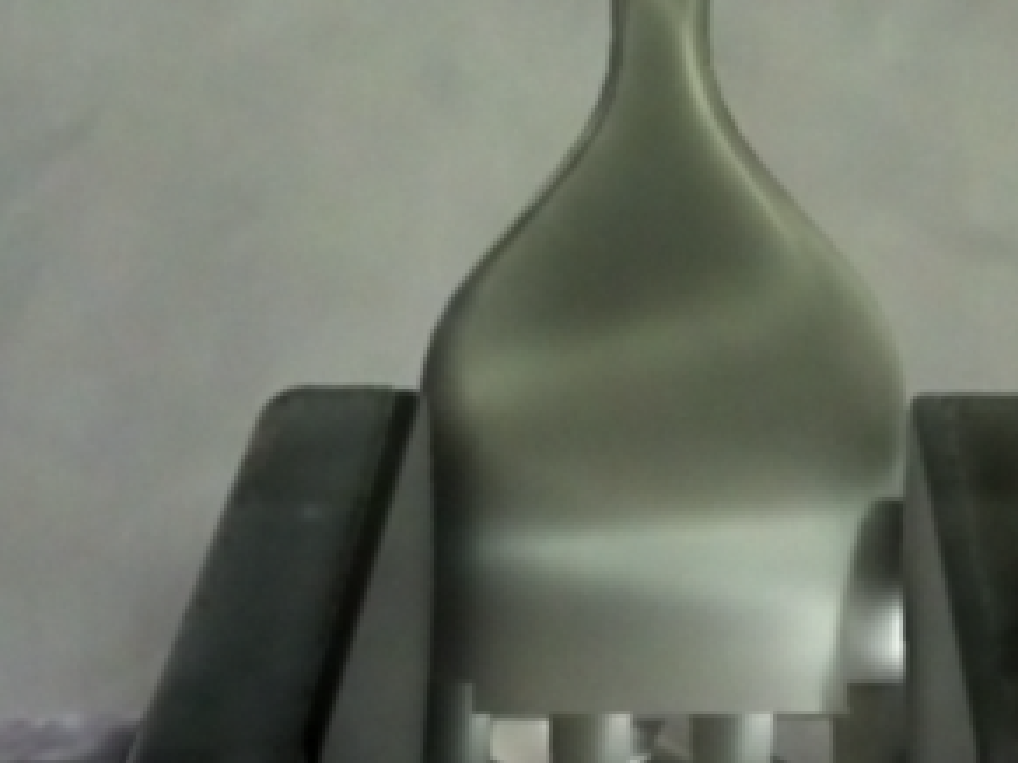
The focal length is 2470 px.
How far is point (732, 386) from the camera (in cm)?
11.7
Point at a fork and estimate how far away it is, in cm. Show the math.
Location: (610, 579)
Opposite edges: (427, 353), (898, 353)
Span in the image = 898 - 427 = 471 px
Actual span ~ 2.2 cm
Distance = focal length * actual span / span in the image = 2470 * 2.2 / 471 = 11.5 cm
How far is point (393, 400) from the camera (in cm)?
10.7
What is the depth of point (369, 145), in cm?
33.9
